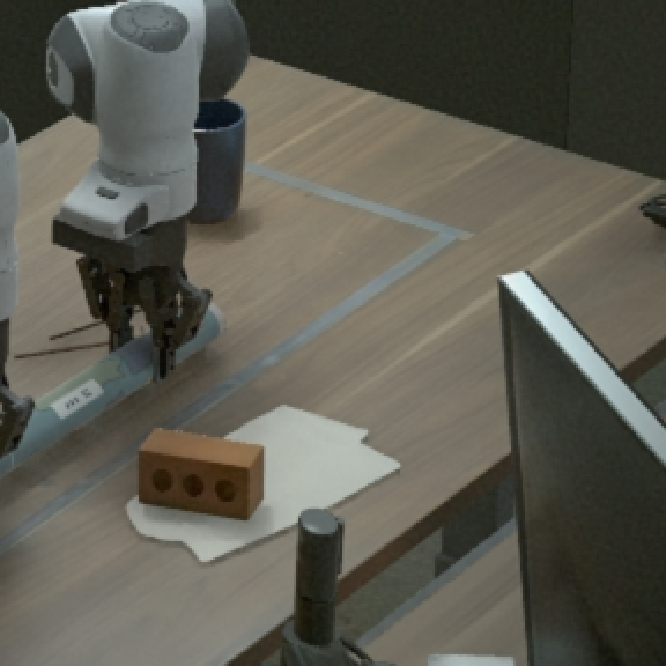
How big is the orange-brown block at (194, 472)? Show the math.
Real size ≈ 10.8 cm
Opposite edges: (139, 464), (263, 484)
Size in pixels = √((263 − 139)² + (484 − 464)²) = 126 px
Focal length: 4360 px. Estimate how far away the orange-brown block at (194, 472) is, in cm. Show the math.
Depth = focal length × real size ÷ size in pixels = 4360 × 10.8 ÷ 126 = 373.7 cm
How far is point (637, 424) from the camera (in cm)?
298.4
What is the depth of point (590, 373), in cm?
304.6
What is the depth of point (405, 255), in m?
4.160
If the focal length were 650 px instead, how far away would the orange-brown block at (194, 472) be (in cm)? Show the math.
Depth = focal length × real size ÷ size in pixels = 650 × 10.8 ÷ 126 = 55.7 cm
